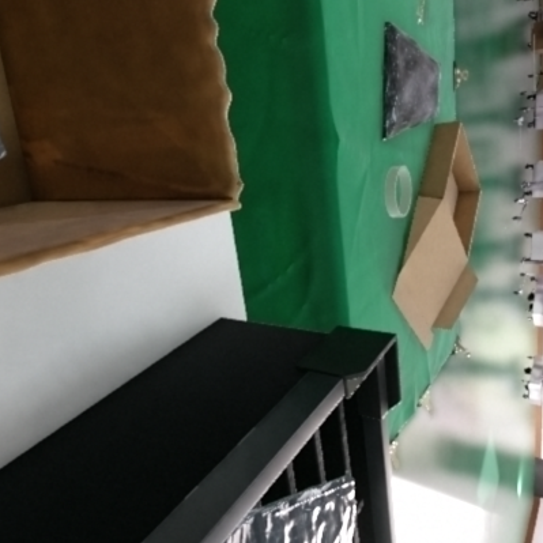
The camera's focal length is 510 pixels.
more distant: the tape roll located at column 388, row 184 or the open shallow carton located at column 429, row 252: the open shallow carton
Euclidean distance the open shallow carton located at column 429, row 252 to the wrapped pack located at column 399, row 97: 29.9 centimetres
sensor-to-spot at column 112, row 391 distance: 36.4 centimetres
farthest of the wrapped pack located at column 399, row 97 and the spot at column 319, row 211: the wrapped pack located at column 399, row 97
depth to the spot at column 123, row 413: 33.5 centimetres
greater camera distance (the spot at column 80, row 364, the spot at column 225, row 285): the spot at column 225, row 285
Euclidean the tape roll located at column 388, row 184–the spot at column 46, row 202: 67.2 centimetres
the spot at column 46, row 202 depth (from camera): 28.0 centimetres
